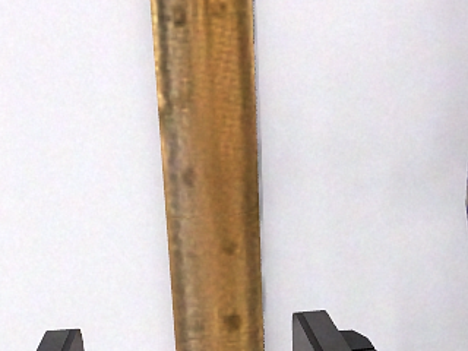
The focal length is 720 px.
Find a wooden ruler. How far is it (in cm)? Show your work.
Location: (206, 243)
Edge pixels: (163, 190), (258, 183)
Apparent span = √((258 − 163)² + (190 − 183)²) = 95 px
Actual span ≈ 3.1 cm
Distance from the camera = focal length × actual span ÷ apparent span = 720 × 3.1 ÷ 95 = 23.5 cm
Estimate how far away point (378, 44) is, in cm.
22.6
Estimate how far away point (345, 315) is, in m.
0.253
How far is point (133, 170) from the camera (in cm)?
23.4
